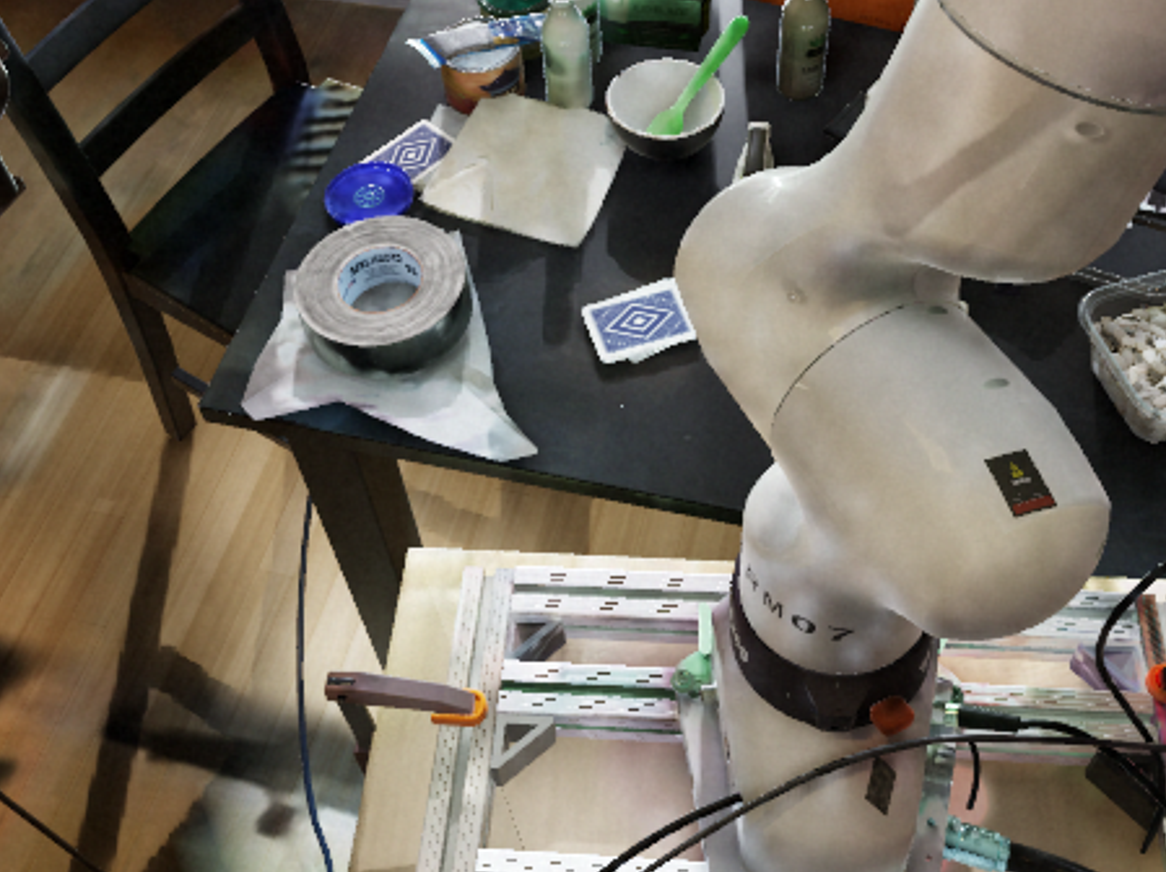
How far back from the lens is the pale sheet at (x=297, y=382)? Use m. A rough figure will do. Reply in plain English.
The camera is 1.2 metres from the pale sheet at (x=297, y=382).
Would the cream paper at (x=562, y=180) make it through a 0.07 metres-wide passage?
No
Can you tell how far the chair at (x=240, y=237) is from the camera? Use m. A rough figure will do. Reply in plain English.
Estimated at 1.7 metres.
